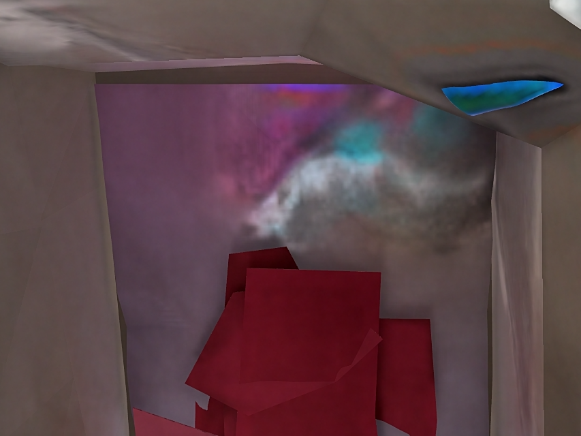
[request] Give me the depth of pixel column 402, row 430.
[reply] Approximately 7.1 inches.
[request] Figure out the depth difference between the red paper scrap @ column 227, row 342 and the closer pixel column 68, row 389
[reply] Roughly 1.7 inches farther from the camera.
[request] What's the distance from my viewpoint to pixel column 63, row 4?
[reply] 3.6 inches from the camera.
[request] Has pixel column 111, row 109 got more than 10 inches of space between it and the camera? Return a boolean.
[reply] False
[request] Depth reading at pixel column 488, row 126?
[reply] 4.8 inches.
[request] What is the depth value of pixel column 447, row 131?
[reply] I'd estimate 6.8 inches.
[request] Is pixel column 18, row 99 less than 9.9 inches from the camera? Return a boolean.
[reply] True
